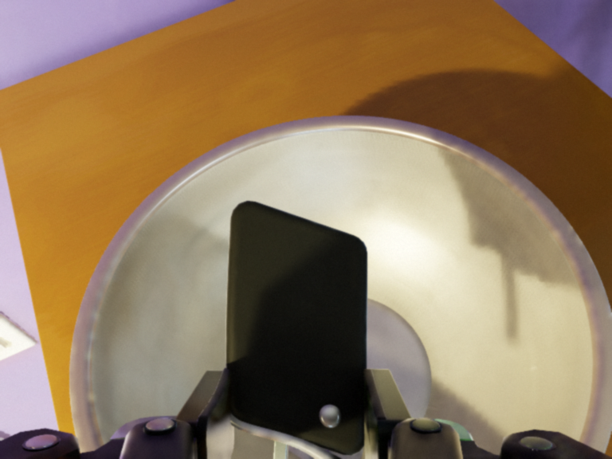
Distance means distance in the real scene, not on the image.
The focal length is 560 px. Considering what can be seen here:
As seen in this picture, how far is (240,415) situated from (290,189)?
16.0 centimetres

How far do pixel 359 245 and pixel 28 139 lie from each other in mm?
324

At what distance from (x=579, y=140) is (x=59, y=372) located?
0.32 meters

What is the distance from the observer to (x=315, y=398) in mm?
139

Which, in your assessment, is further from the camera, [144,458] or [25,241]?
[25,241]

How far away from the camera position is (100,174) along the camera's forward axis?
0.36 meters

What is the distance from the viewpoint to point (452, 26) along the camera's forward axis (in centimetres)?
40.5

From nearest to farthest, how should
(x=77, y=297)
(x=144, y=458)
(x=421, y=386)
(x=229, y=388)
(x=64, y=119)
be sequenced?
1. (x=144, y=458)
2. (x=229, y=388)
3. (x=421, y=386)
4. (x=77, y=297)
5. (x=64, y=119)

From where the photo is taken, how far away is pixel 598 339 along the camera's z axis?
191 millimetres

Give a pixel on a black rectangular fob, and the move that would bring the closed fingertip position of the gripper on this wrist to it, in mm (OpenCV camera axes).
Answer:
(307,346), offset (3, -16, -4)

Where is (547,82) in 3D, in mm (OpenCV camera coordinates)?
(157, -96, 364)

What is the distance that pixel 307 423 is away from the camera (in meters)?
0.14

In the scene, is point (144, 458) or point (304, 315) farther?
point (304, 315)

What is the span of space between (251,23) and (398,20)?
11.2 centimetres

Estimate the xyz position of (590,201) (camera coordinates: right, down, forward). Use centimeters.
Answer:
(15.8, -1.6, 31.1)

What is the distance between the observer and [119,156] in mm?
369

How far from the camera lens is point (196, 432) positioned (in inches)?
4.21

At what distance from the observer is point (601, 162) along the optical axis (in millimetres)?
325
